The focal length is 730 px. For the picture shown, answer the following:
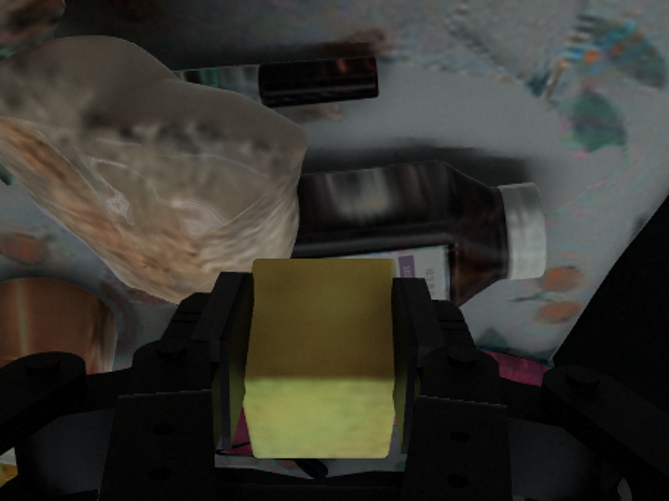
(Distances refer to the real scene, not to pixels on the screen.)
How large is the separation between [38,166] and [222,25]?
8.8 cm

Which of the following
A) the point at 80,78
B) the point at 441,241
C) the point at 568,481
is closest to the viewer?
the point at 568,481

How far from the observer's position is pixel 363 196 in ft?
0.94

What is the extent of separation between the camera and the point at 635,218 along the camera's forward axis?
13.01 inches

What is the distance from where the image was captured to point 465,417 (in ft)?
0.30

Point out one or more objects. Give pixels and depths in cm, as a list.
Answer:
- small yellow block (334, 306): 16.2 cm

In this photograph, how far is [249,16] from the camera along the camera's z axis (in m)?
0.26

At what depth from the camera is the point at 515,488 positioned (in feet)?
0.38

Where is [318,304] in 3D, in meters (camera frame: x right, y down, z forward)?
(-0.004, 0.012, 0.162)

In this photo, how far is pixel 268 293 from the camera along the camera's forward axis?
6.50 inches

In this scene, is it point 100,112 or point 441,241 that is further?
point 441,241

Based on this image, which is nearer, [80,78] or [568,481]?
[568,481]

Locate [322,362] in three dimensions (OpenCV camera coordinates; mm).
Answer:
(-2, 23, 152)

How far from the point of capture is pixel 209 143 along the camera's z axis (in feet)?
0.66

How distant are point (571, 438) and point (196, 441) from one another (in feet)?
0.19

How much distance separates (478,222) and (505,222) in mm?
12

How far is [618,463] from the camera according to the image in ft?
0.32

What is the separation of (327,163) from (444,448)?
229 mm
